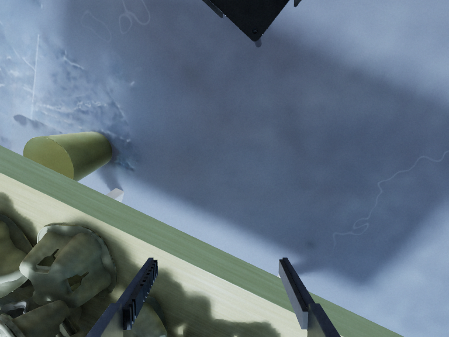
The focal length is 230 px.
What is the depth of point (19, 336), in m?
0.212
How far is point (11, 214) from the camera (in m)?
0.307
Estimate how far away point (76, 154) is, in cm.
88.3
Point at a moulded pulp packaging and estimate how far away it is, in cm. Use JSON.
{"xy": [82, 250], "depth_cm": 27.5}
